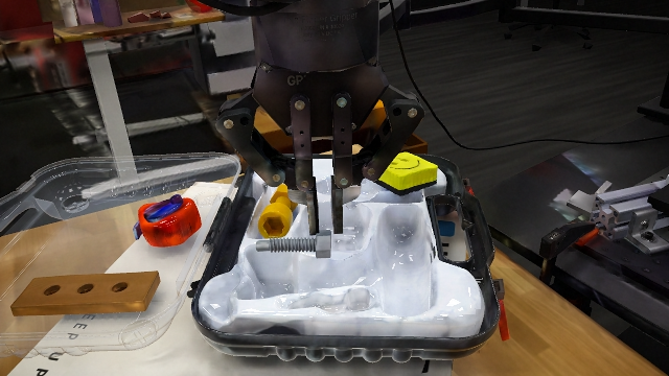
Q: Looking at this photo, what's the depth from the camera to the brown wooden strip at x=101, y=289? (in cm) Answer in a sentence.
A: It's about 47.2 cm away.
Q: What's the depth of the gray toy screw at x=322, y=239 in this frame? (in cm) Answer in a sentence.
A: It's 38.2 cm away.
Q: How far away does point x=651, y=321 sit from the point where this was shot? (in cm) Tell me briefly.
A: Approximately 59.7 cm.
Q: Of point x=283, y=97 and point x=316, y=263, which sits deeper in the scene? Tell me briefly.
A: Point x=316, y=263.
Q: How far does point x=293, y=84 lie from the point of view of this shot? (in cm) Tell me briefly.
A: Around 33.1 cm.
